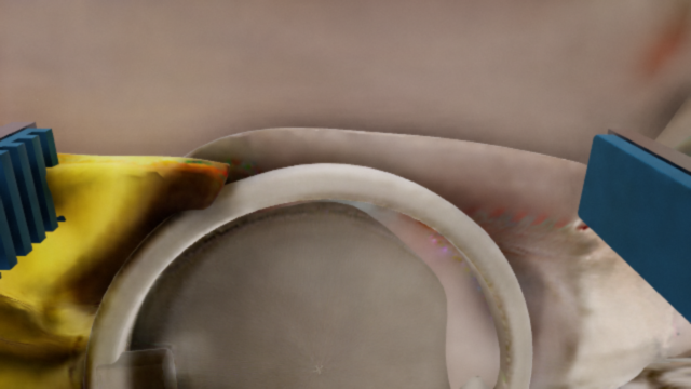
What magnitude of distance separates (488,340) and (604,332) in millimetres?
26

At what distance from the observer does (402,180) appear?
100 mm

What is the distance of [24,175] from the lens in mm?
76

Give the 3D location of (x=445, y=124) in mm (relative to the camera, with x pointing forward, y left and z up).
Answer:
(116, -23, 16)

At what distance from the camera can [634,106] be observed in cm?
11.6

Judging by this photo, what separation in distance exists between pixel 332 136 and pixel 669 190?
5.6 centimetres

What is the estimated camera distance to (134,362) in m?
0.101

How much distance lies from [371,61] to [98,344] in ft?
0.260

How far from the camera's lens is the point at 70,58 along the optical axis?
10.4cm

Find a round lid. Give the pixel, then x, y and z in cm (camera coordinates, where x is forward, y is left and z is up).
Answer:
[315, 303], at (11.2, 0.7, -2.4)

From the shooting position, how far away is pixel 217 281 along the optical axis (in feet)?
0.354

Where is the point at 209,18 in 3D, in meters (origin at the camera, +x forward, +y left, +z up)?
(0.101, 0.027, 0.035)

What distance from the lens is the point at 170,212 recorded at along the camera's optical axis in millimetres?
97

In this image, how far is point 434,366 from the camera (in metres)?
0.120

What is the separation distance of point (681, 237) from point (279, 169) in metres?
0.066
